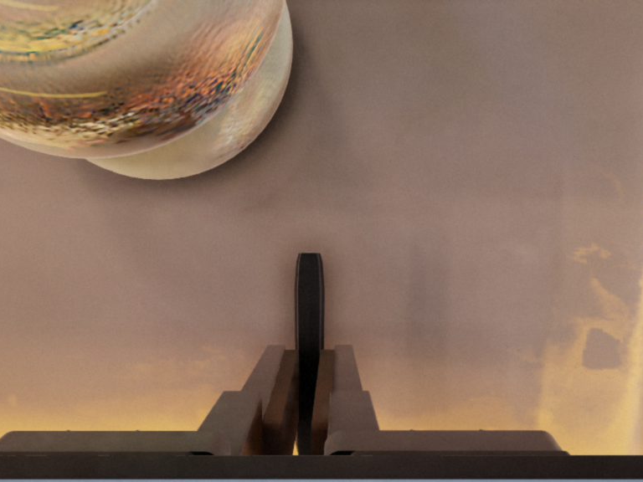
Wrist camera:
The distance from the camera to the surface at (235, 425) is 10.7 cm.
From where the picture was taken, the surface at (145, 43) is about 11.4 cm away.
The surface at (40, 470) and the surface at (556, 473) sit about 4.6 cm from each other.
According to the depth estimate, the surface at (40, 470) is 7.1 cm from the camera.
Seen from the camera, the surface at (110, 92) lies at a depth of 11.7 cm.
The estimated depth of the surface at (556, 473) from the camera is 6.9 cm.
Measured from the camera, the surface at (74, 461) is 7.3 cm away.
